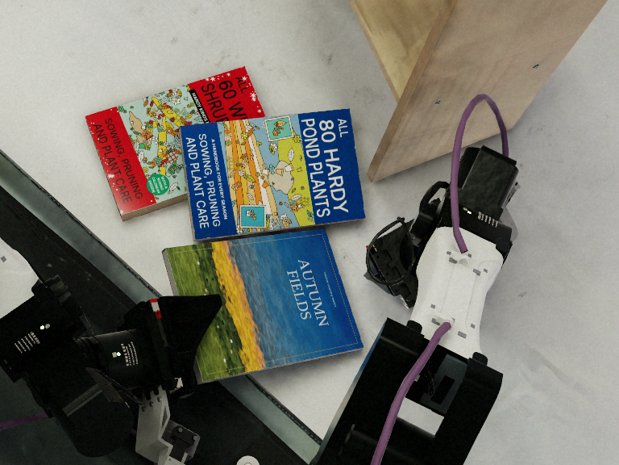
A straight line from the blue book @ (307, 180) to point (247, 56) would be 19 cm long.
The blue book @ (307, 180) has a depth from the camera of 117 cm.
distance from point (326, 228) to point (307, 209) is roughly 4 cm
